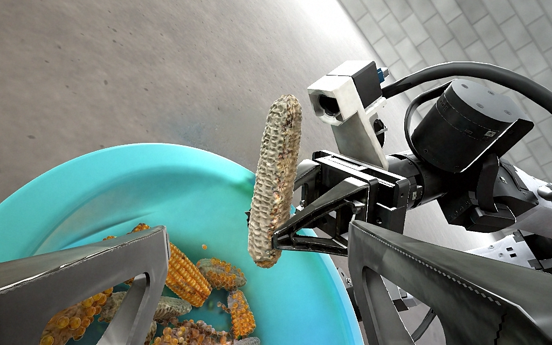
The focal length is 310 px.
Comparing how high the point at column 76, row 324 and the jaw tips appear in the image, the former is lower.
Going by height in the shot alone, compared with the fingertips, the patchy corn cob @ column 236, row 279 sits lower.
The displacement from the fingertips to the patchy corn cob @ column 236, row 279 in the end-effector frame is 0.049m to the left, 0.233m down and 0.269m forward.
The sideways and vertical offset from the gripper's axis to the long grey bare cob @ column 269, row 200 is 0.002m to the right and 0.031m down.
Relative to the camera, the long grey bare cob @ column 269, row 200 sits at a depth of 0.213m.
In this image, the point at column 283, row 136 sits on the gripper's right.
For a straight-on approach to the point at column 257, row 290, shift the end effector 0.022m to the left and 0.263m down.
